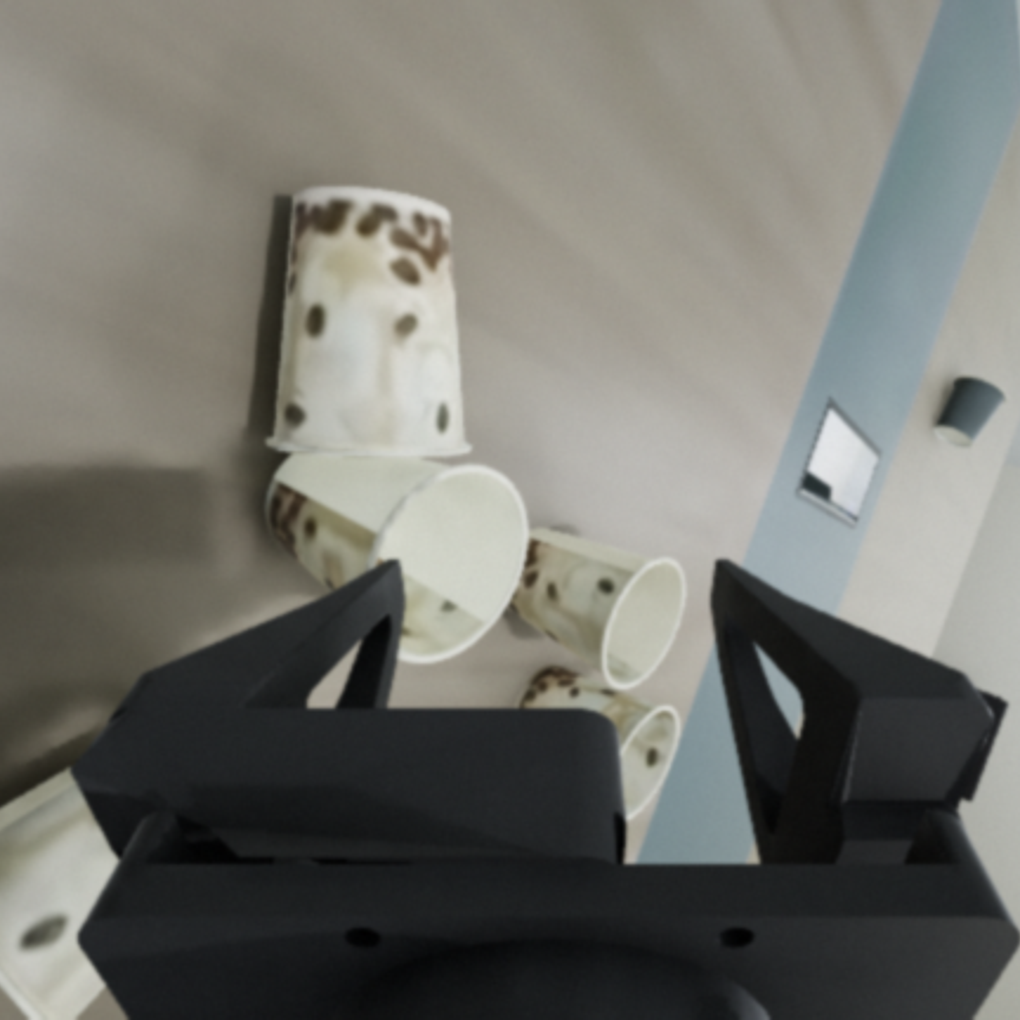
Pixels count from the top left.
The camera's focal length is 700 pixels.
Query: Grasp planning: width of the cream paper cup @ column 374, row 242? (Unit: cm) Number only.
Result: 6.1
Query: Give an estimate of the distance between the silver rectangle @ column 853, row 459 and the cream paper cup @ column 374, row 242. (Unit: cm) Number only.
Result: 76.0
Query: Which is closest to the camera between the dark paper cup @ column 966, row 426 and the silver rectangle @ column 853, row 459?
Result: silver rectangle
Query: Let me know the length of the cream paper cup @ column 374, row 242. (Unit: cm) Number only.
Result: 9.1
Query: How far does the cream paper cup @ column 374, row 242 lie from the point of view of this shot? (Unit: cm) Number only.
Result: 23.9
